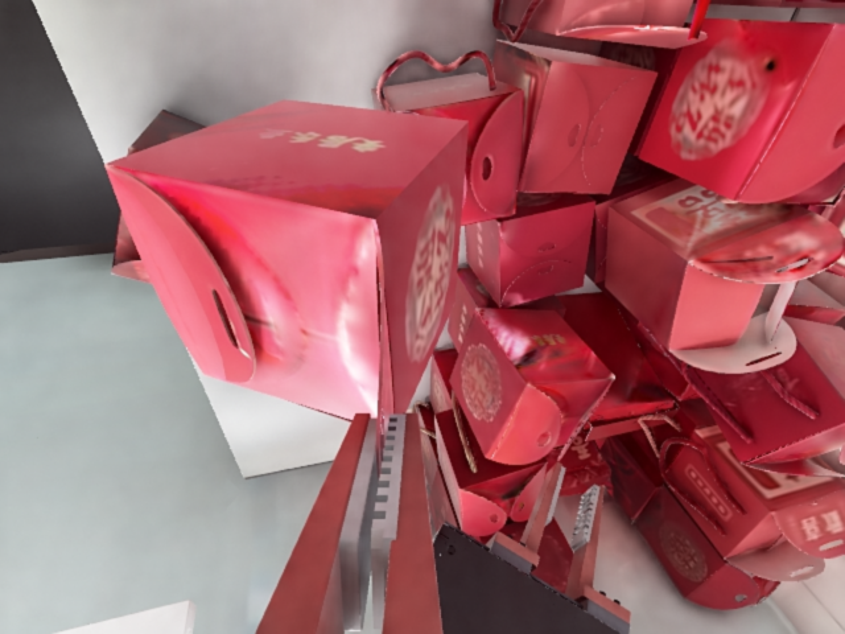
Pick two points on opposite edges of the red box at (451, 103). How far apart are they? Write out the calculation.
Physical span: about 12.4 cm
Edge pixels: (412, 51), (516, 189)
Apparent span = sqrt((516 - 412)^2 + (189 - 51)^2) = 173 px
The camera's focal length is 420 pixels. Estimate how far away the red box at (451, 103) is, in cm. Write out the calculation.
Depth = focal length * physical span / apparent span = 420 * 12.4 / 173 = 30.1 cm
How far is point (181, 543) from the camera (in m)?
0.523
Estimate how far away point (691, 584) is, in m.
0.471
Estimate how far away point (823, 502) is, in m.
0.379
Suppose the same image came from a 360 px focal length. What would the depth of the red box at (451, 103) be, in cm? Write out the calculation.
Depth = focal length * physical span / apparent span = 360 * 12.4 / 173 = 25.8 cm
